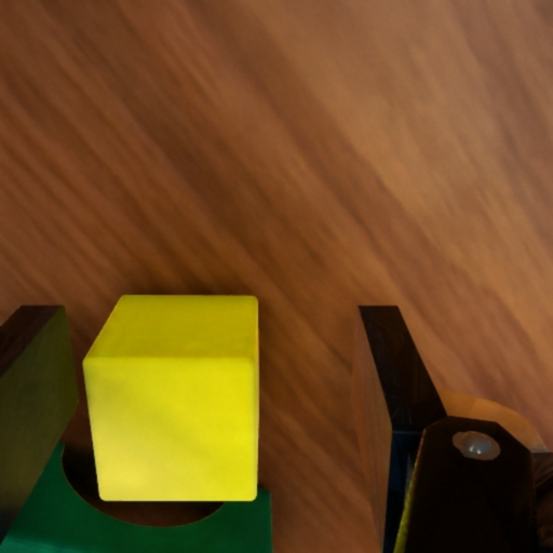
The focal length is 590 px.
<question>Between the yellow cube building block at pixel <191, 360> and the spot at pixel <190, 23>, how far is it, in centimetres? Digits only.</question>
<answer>6.1</answer>
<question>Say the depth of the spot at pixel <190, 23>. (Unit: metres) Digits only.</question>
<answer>0.106</answer>
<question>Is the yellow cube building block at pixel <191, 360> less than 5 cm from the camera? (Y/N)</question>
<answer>N</answer>
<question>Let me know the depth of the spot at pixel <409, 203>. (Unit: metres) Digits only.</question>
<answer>0.119</answer>
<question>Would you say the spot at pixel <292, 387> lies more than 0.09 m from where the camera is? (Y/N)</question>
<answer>Y</answer>
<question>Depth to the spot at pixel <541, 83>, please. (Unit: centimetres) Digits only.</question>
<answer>11.1</answer>
